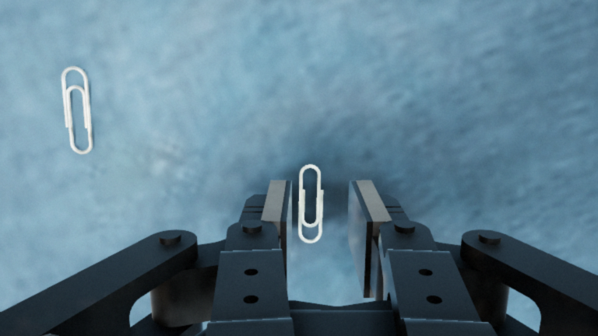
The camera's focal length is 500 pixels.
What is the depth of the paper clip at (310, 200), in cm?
17.7
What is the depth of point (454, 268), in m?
0.09
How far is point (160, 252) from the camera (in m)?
0.11
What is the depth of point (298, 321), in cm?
8.4
